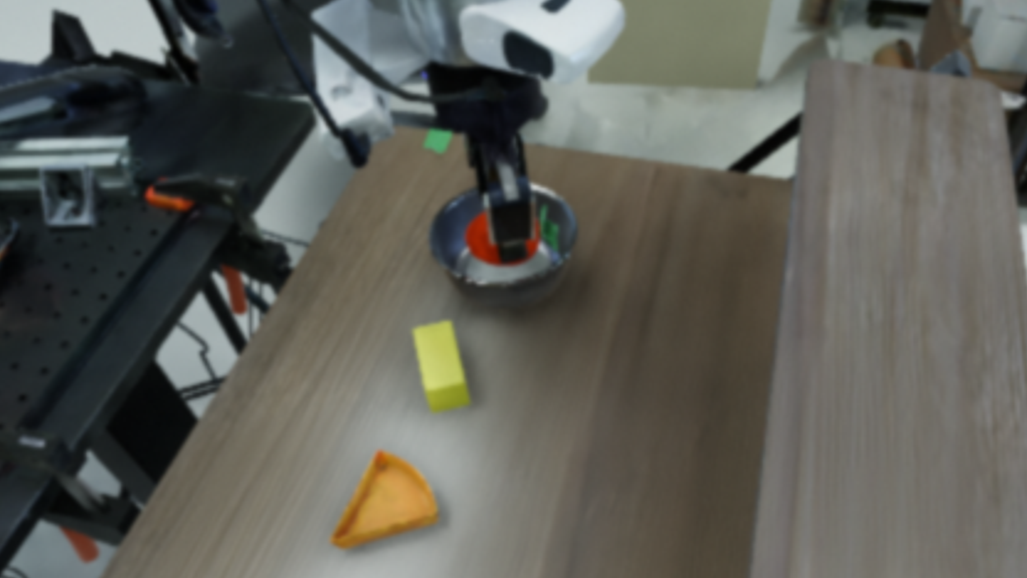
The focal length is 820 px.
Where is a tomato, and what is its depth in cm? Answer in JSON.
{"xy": [475, 238], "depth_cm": 61.0}
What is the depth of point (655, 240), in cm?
71.2
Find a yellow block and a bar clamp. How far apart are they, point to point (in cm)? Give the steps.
Yellow block: pixel (438, 393), depth ≈ 58.6 cm
Bar clamp: pixel (99, 512), depth ≈ 60.5 cm
Gap in the image plane ≈ 26.9 cm
Depth gap = 60.5 − 58.6 = 1.9 cm
Total distance = √(gap in the image plane² + depth gap²) = √(26.9² + 1.9²) = 27.0 cm
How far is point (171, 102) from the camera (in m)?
0.846
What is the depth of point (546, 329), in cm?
65.1
